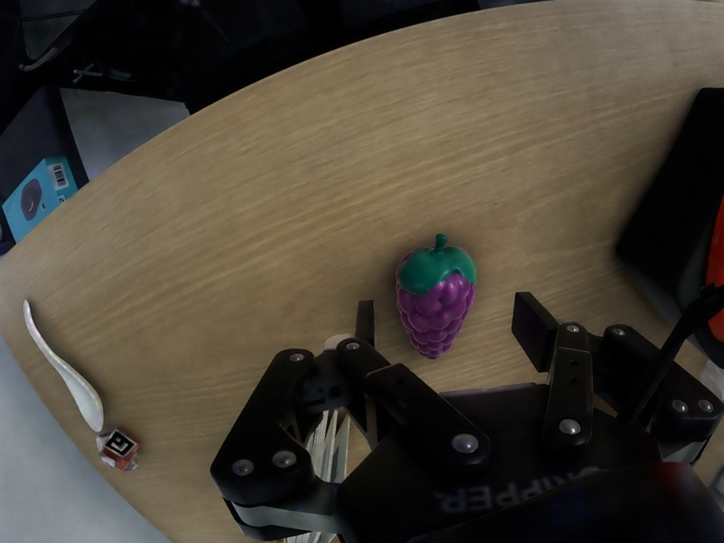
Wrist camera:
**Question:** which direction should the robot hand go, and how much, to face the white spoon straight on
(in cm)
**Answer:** left: 31.1, then down: 12.4

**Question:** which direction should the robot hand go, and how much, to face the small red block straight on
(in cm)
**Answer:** left: 27.6, then down: 17.6

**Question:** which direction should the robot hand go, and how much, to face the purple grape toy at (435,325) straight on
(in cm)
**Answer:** left: 0.2, then down: 1.3

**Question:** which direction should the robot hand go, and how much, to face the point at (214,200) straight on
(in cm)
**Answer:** left: 13.0, then up: 4.6

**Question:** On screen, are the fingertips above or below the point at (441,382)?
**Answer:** above

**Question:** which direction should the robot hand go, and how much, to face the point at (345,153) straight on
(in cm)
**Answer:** left: 5.0, then up: 7.1

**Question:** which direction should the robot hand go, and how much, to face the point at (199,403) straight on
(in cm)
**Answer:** left: 17.3, then down: 11.4

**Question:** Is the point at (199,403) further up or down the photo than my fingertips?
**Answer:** down

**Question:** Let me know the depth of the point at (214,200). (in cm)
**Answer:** 20.1

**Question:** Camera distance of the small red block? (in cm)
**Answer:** 25.4

